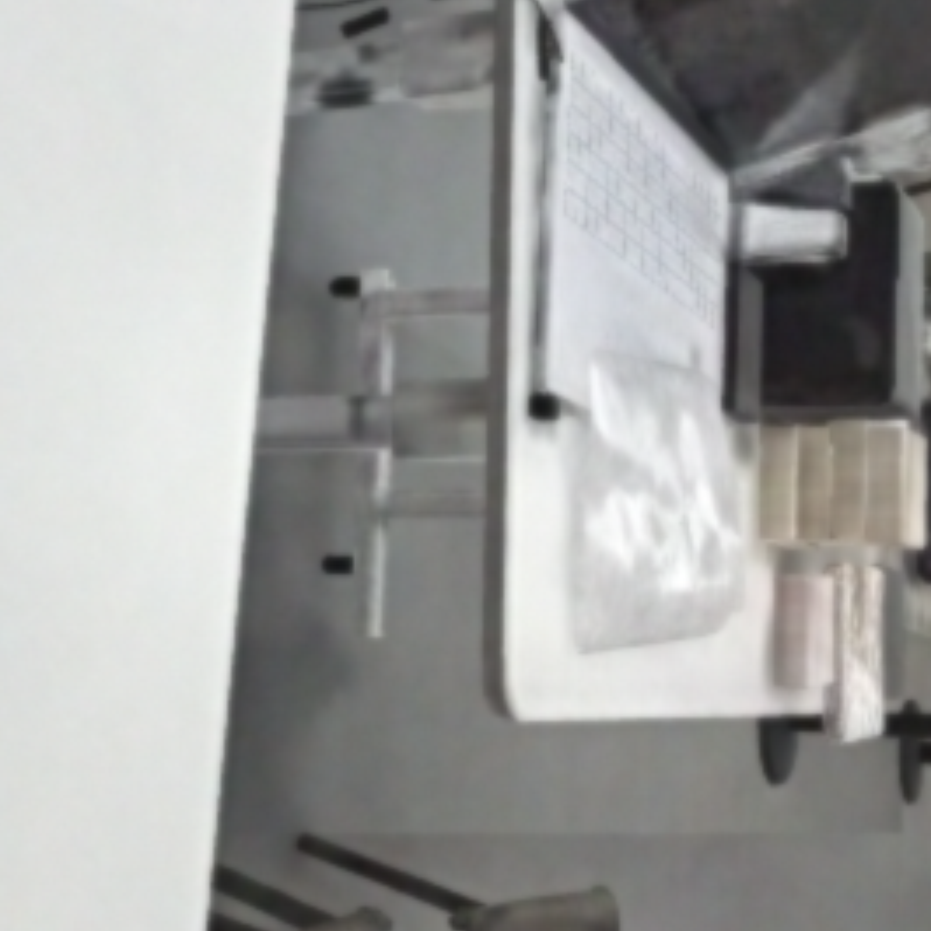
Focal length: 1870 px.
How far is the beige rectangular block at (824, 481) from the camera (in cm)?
159.6
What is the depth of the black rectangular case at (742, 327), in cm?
153.4
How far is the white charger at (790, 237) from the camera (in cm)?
147.4
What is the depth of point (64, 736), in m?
0.552
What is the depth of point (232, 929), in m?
1.774
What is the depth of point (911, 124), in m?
1.540
